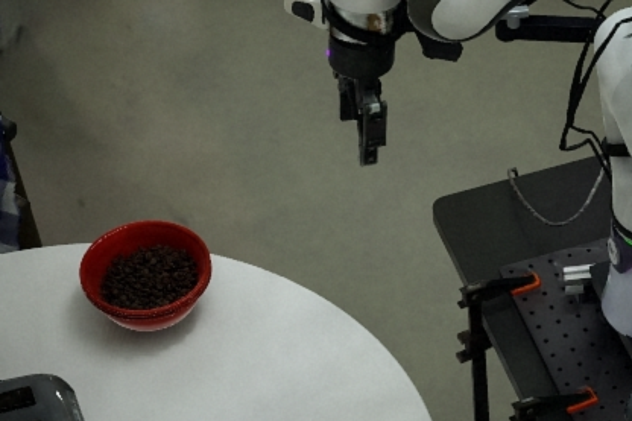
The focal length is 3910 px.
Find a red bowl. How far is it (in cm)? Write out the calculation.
Location: (107, 248)
Endpoints: (79, 267), (209, 267)
Apparent size = 209 - 79 = 130 px
Real size: about 16.5 cm
Depth = focal length * real size / apparent size = 3910 * 16.5 / 130 = 496.3 cm
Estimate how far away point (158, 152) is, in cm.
624.8
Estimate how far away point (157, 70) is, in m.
6.385
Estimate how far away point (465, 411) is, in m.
5.828
